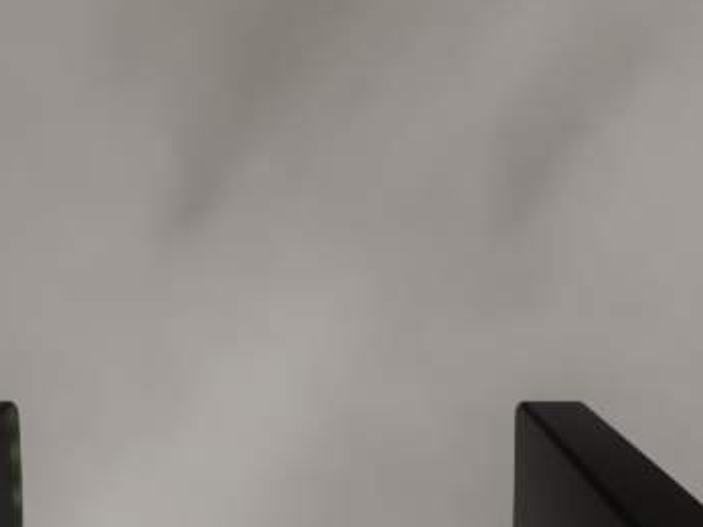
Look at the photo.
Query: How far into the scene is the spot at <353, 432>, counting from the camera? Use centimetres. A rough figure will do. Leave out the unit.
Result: 11
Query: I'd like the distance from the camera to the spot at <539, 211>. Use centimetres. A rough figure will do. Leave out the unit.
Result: 11
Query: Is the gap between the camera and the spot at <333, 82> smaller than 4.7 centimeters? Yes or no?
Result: No
